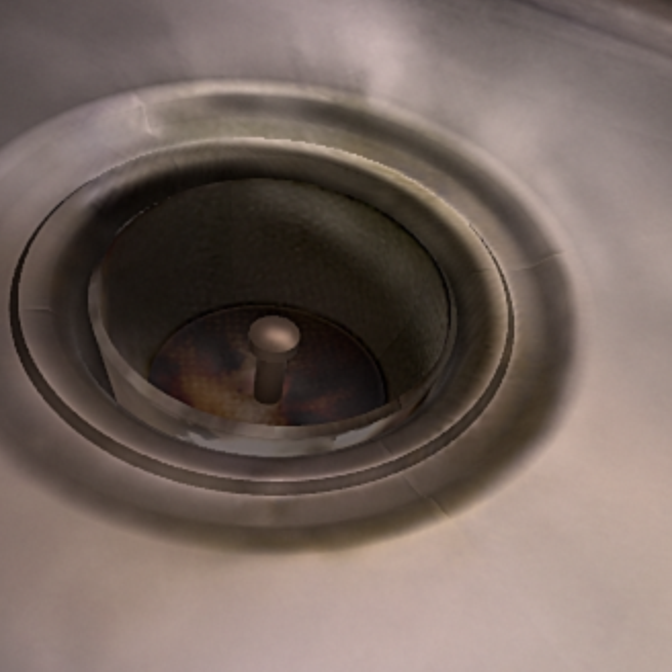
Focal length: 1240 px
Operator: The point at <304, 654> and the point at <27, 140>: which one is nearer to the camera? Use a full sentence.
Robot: Of the point at <304, 654> and the point at <27, 140>, the lower depth value goes to the point at <304, 654>.
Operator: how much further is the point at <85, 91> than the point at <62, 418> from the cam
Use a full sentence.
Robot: From the viewpoint, the point at <85, 91> is farther than the point at <62, 418> by approximately 53 mm.
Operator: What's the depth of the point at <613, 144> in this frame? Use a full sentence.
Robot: The camera is separated from the point at <613, 144> by 270 mm.
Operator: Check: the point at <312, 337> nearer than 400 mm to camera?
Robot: Yes
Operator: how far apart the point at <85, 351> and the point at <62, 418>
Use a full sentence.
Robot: The actual distance between the point at <85, 351> and the point at <62, 418> is close to 30 mm.
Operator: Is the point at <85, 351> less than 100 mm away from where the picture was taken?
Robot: No
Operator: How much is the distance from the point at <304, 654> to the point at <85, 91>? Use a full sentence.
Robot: The straight-line distance between the point at <304, 654> and the point at <85, 91> is 138 mm.
